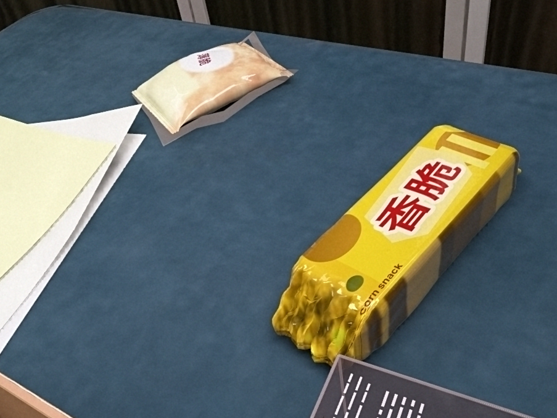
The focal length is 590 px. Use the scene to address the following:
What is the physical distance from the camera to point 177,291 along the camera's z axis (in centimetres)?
38.8

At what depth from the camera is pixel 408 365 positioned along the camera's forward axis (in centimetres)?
32.9

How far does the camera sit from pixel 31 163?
0.511 meters

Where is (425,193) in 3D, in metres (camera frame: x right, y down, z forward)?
(0.090, -0.009, 0.365)

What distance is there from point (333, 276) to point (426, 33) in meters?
0.493

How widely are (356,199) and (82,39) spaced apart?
43.7 centimetres

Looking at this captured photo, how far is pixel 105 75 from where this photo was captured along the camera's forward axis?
61.7cm

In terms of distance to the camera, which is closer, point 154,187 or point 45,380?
point 45,380

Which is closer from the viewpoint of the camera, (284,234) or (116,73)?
(284,234)

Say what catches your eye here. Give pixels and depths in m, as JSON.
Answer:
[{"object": "yellow snack packet", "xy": [438, 183], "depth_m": 0.370}, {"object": "beige snack bag", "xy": [173, 96], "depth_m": 0.521}]

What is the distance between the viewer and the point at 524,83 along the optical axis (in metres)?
0.502

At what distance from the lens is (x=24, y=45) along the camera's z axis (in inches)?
27.57

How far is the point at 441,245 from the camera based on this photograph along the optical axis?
0.341m

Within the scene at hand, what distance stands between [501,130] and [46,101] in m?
0.435

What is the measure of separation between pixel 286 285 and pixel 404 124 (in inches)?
7.29

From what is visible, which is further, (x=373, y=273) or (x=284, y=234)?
(x=284, y=234)

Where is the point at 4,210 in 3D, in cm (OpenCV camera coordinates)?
(-22.3, 0.2, 46.8)

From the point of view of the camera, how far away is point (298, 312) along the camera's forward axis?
1.093 feet
